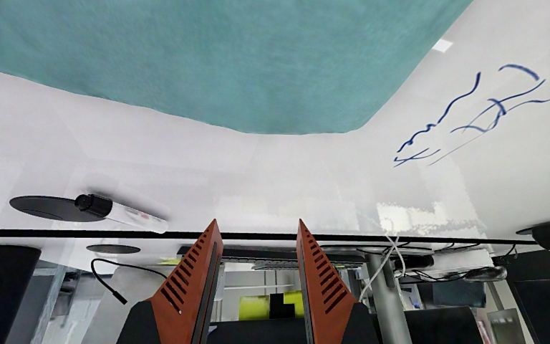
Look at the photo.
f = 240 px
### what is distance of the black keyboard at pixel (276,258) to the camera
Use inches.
I'd estimate 19.3 inches.

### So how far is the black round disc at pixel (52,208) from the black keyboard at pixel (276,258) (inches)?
~14.4 inches

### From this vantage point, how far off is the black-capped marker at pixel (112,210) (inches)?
The depth is 9.8 inches.

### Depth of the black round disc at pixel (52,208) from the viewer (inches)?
I'd estimate 10.5 inches.

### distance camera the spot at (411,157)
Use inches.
Looks like 8.1 inches.

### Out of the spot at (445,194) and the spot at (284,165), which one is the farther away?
Looks like the spot at (445,194).

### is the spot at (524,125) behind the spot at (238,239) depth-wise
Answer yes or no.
no

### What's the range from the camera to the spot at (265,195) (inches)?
Roughly 10.6 inches from the viewpoint.

